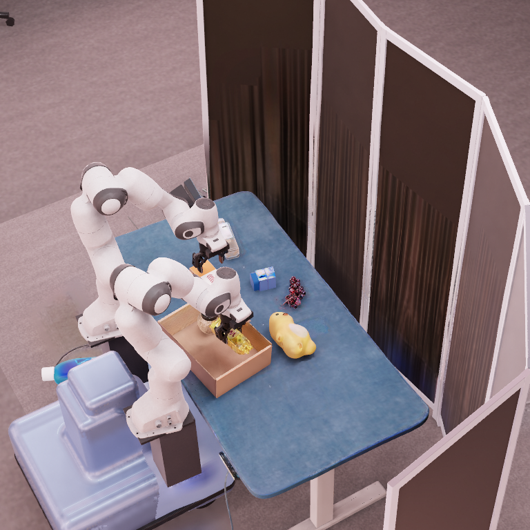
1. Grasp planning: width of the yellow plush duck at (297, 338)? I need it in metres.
0.11 metres
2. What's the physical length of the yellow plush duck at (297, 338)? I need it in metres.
0.21 metres
